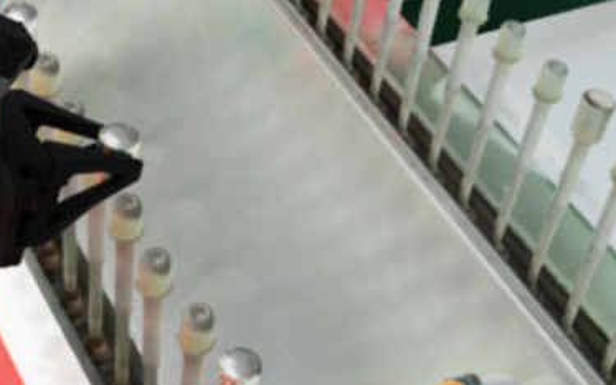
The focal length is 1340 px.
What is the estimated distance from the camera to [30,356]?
1.020 metres

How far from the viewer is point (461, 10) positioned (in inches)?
43.68

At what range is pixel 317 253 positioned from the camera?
113.6 cm

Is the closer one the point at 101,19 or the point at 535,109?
the point at 535,109

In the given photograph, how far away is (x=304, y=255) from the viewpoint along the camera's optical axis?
3.715 feet

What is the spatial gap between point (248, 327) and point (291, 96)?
292mm

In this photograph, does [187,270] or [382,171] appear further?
[382,171]

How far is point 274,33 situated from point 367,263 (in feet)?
1.026

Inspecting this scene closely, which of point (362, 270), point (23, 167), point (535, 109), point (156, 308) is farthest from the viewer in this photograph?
point (362, 270)

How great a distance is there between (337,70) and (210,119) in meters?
0.145

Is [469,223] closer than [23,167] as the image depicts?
No

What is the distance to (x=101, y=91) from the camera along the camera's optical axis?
124.6 centimetres

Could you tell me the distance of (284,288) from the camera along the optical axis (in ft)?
3.617

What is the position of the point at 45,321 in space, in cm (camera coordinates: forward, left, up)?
(104.5, 20.6, -10.1)

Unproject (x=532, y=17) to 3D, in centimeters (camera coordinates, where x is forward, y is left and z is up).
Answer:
(153.5, -25.3, 19.8)

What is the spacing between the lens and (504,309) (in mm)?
1120

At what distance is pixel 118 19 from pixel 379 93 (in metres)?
0.268

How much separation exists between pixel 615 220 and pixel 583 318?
126 mm

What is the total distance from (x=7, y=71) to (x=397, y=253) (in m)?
0.504

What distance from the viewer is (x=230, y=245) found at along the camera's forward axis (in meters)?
1.129

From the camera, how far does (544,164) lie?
4.432ft

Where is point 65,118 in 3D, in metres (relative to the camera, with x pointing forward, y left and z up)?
(0.802, 0.146, 0.045)

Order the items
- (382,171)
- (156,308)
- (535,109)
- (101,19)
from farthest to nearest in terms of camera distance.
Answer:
(101,19) → (382,171) → (535,109) → (156,308)
